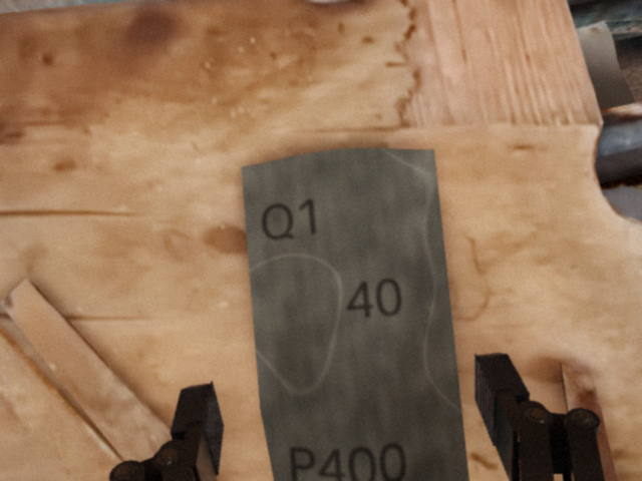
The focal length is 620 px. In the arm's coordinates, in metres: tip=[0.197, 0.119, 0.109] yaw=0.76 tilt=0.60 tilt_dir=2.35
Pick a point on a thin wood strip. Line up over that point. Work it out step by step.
Thin wood strip: pixel (46, 320)
Going straight down, the gripper lands at: (344, 376)
Offset right in the image ≈ -0.097 m
Offset up in the image ≈ 0.029 m
Image right, in the arm's axes = (cos(yaw), sin(yaw)) = (cos(0.76), sin(0.76)) = (0.725, 0.689)
Image up, in the arm's axes = (-sin(yaw), cos(yaw)) = (-0.689, 0.725)
Move = offset right × image right + offset up × image up = -0.097 × (0.725, 0.689) + 0.029 × (-0.689, 0.725) = (-0.090, -0.046) m
New position = tip + move = (0.197, 0.119) + (-0.090, -0.046) = (0.107, 0.073) m
Length of the move = √((-0.090)² + (-0.046)²) = 0.101 m
Lined up already (within 0.02 m)? 0.101 ≥ 0.02, so no
